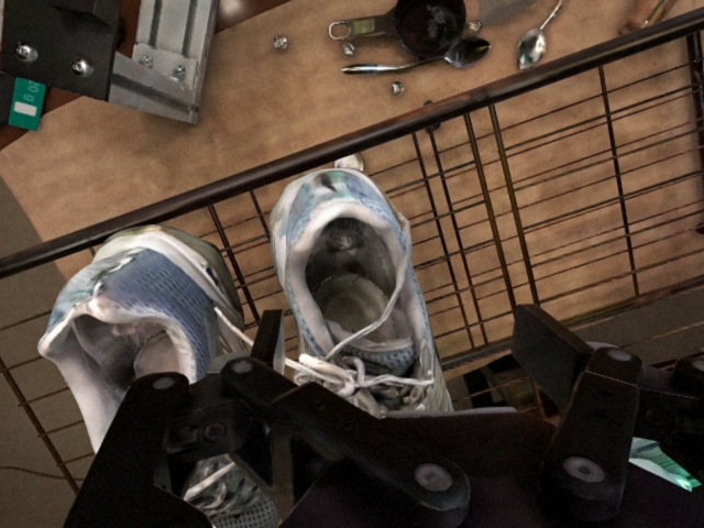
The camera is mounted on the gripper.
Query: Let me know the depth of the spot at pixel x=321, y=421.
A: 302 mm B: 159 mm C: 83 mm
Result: C
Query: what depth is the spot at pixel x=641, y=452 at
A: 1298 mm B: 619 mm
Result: B
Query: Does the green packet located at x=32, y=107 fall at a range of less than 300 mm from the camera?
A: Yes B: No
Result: B
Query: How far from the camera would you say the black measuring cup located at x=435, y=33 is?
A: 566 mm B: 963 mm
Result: A
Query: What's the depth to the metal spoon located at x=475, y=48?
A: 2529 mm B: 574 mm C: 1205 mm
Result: B
